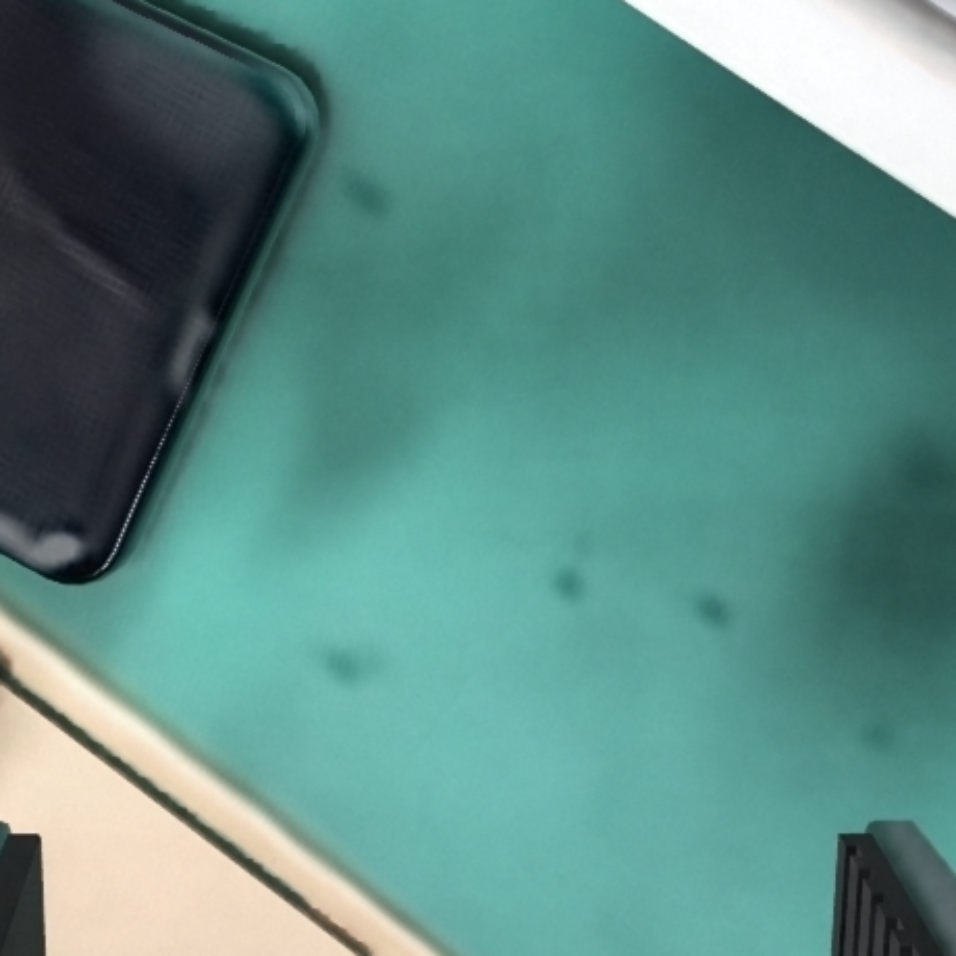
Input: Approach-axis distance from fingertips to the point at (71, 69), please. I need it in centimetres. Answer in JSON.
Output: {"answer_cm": 8.4}
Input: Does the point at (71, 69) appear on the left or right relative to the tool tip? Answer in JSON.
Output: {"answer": "left"}
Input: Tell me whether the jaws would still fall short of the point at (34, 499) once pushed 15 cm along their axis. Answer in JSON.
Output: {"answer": false}
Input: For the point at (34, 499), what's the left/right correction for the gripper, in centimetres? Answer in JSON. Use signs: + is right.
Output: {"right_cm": -5.1}
